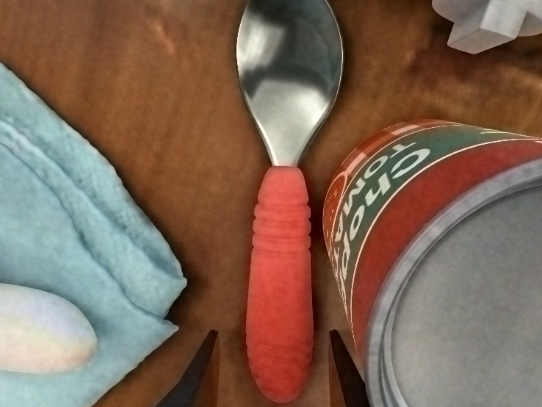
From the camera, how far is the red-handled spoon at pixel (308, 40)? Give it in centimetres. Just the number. 13.6
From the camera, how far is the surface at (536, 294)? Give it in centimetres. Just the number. 7.5
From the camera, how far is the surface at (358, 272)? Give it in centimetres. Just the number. 8.7
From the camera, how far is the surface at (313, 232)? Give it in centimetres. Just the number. 15.5
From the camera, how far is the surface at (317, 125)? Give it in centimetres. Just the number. 14.1
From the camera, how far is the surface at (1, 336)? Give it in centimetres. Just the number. 12.9
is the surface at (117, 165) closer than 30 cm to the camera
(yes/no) Yes.
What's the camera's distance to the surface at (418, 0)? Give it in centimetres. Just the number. 13.8
